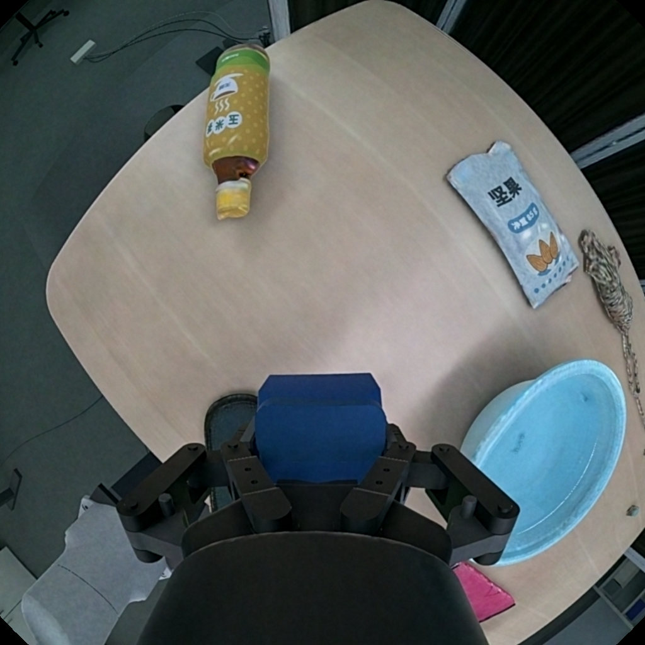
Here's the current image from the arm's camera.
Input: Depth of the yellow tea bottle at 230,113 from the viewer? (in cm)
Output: I'd say 22.6 centimetres.
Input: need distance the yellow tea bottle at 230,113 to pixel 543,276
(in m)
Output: About 0.375 metres apart.
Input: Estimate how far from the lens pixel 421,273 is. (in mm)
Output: Around 299 millimetres.
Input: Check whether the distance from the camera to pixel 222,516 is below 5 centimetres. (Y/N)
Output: N
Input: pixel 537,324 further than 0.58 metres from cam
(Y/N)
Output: N
